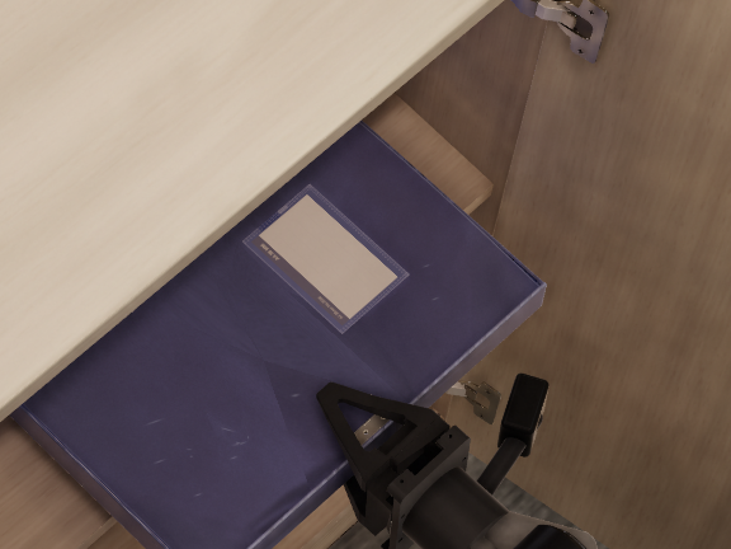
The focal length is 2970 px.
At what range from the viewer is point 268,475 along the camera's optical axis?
6.336ft

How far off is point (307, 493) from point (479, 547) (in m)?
0.117

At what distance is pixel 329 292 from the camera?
1994 millimetres

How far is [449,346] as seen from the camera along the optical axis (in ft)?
6.495

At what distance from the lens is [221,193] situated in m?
1.608

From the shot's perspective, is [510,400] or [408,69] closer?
[408,69]

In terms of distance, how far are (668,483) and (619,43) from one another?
53.6 cm

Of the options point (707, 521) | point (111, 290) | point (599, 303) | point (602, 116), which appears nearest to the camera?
point (111, 290)

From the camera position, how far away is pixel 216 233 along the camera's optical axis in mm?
1605

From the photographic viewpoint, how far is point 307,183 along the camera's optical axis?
79.97 inches

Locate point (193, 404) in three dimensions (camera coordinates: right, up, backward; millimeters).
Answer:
(-113, -85, -1952)

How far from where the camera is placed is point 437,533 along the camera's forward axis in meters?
1.913

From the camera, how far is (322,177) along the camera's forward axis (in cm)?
203.3

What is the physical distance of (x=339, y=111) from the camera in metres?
1.635

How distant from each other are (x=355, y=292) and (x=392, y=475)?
14.4 centimetres

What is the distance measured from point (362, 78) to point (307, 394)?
1.205 ft

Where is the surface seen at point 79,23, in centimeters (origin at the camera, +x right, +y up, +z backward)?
(-15.9, 13.9, -164.7)

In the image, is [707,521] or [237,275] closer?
[237,275]

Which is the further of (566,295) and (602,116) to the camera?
(566,295)

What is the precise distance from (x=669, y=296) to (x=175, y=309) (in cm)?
33.8

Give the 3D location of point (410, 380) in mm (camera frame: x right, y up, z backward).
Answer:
(30, -70, -1967)

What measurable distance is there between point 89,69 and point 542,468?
2.779ft

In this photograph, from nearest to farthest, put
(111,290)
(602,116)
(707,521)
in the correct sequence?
1. (111,290)
2. (602,116)
3. (707,521)
